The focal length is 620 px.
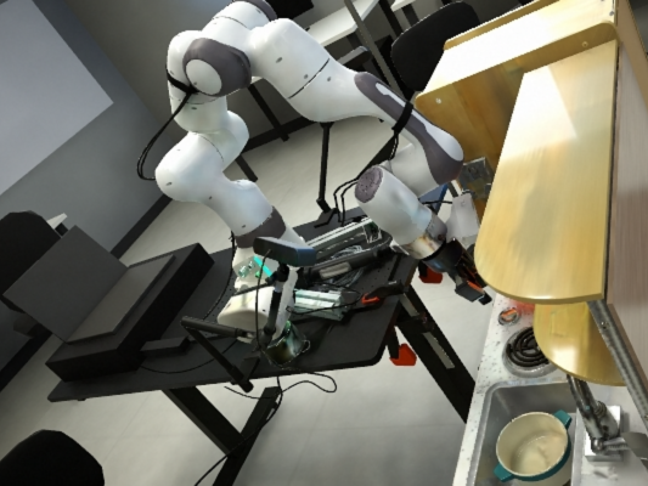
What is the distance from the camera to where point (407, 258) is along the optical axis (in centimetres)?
135.2

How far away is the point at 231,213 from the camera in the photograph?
54.52 inches

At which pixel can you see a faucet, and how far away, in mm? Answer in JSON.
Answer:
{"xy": [591, 419], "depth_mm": 813}

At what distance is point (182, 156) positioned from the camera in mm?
1295

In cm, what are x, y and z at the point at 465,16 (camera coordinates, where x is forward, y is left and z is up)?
(244.3, -56.1, 90.2)

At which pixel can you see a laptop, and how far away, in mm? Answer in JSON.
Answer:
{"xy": [103, 293], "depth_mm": 1982}

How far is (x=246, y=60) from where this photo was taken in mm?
1032

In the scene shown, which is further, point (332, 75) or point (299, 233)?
point (299, 233)

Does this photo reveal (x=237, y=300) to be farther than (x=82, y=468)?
No

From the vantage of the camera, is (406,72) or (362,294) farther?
(406,72)

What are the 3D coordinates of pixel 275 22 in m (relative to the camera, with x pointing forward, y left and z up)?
(1.033, 0.081, 0.369)

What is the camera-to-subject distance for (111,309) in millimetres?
1851

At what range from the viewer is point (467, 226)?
1.100m

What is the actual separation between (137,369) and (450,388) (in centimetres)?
83.1

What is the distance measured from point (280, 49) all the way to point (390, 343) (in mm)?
659

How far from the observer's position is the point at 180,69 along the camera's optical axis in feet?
3.731

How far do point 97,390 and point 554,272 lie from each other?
4.655ft

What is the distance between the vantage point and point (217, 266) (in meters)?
1.944

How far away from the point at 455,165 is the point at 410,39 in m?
1.533
